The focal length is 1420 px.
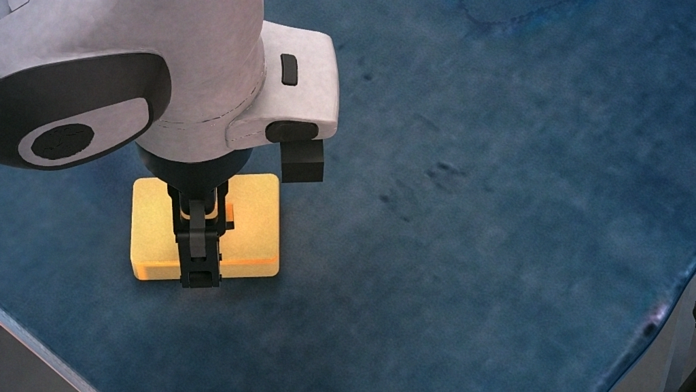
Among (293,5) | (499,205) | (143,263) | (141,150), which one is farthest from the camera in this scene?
(293,5)

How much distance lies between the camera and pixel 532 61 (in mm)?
1102

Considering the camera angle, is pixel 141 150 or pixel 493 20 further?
pixel 493 20

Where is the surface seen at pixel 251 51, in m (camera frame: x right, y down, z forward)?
(-0.053, -0.079, 0.781)

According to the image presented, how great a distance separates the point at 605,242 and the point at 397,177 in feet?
0.521

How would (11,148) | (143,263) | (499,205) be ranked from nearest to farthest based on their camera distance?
(11,148) → (143,263) → (499,205)

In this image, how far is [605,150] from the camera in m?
1.069

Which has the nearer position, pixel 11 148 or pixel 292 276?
pixel 11 148

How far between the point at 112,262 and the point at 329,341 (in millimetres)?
165

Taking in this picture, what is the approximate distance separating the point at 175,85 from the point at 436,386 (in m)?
0.331

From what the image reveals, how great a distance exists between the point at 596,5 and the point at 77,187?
430mm

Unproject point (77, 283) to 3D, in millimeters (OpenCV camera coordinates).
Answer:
(-190, 62, 1002)

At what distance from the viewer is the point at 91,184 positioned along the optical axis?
1.038 meters

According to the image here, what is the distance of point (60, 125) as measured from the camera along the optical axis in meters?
0.710

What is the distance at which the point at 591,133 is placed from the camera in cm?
107.5

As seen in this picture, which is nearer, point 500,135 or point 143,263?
point 143,263

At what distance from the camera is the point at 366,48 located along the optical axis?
1101mm

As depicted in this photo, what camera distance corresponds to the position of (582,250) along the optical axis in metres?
1.031

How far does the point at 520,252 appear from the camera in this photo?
3.371ft

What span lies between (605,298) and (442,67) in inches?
8.70

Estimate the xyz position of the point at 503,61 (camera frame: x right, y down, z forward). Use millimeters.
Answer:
(121, -104, 1101)

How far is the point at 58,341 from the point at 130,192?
124 mm

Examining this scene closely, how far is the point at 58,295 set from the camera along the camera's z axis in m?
0.998
